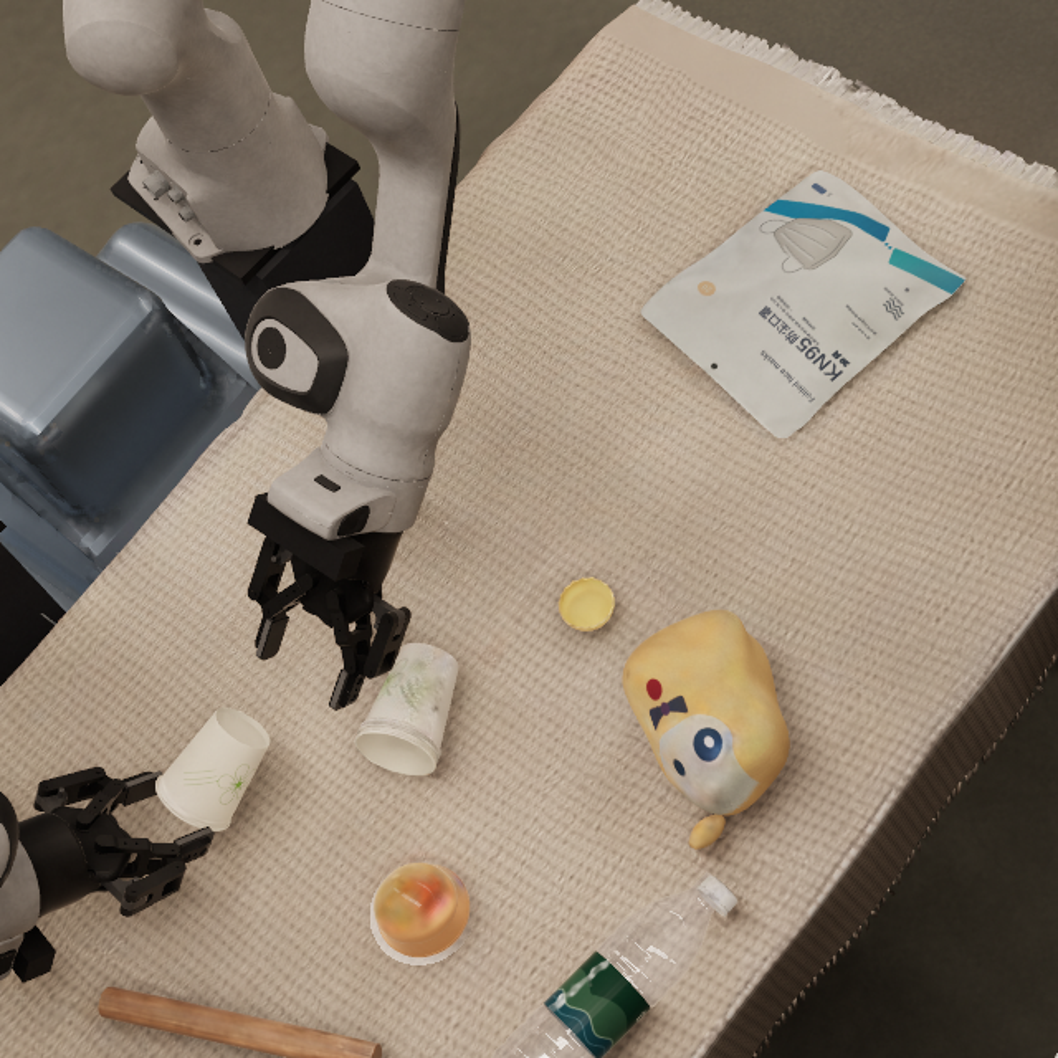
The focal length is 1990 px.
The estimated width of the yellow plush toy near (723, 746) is 11 cm.
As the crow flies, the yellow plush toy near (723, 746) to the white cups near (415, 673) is 28 cm.
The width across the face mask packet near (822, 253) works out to 23 cm.
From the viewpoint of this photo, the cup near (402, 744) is 169 cm away.
